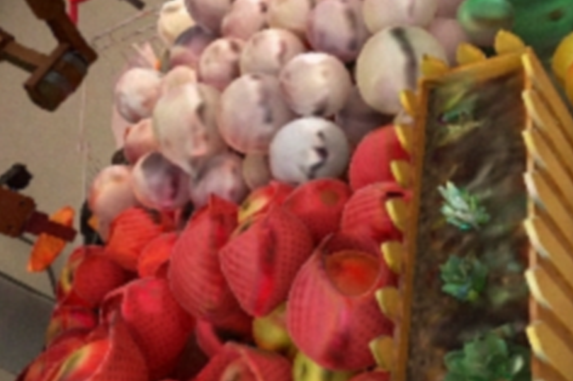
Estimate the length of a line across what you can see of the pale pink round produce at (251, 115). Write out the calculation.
Physical size: about 8.7 cm
Edge pixels: (226, 143), (279, 86)
Size in the image = sqrt((279 - 226)^2 + (143 - 86)^2) = 78 px
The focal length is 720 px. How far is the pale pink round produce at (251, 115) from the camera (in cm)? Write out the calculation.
Distance from the camera = focal length * physical size / size in the image = 720 * 8.7 / 78 = 80.3 cm
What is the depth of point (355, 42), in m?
0.807
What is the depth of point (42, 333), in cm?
154.3
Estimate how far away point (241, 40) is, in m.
0.913
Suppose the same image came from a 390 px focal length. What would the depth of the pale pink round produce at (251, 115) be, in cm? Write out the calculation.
Distance from the camera = focal length * physical size / size in the image = 390 * 8.7 / 78 = 43.5 cm
